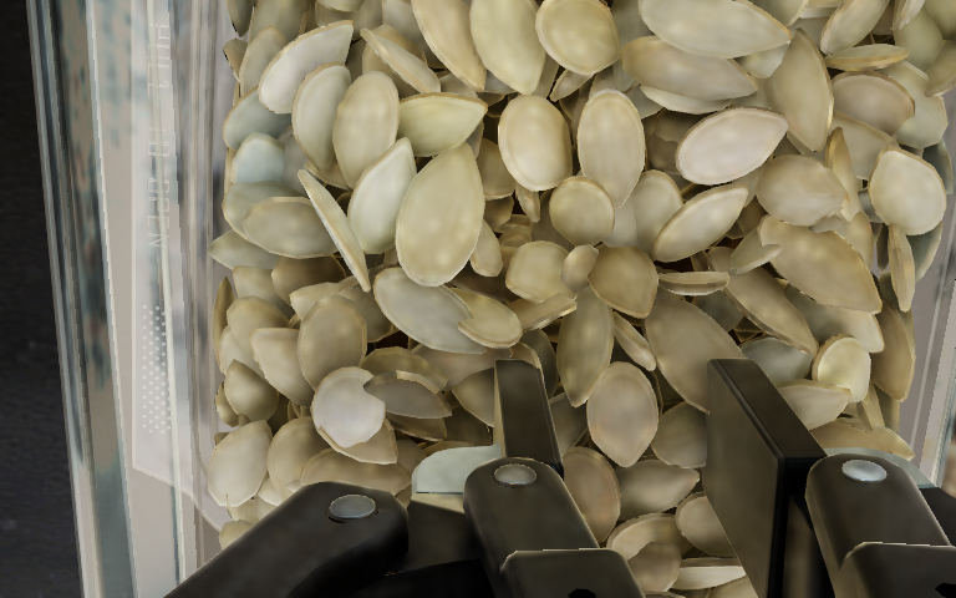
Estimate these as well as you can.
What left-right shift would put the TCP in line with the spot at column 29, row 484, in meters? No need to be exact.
Should be 0.11 m to the left.
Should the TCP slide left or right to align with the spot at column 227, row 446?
The spot at column 227, row 446? left.
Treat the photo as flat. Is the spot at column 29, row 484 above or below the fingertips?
The spot at column 29, row 484 appears below the fingertips in the photo.
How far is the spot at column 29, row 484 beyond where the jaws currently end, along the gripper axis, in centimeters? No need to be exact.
The spot at column 29, row 484: 5 cm.
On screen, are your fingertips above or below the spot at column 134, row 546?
The fingertips appear above the spot at column 134, row 546 in the frame.
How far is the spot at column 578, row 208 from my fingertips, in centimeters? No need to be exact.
Approximately 3 cm.
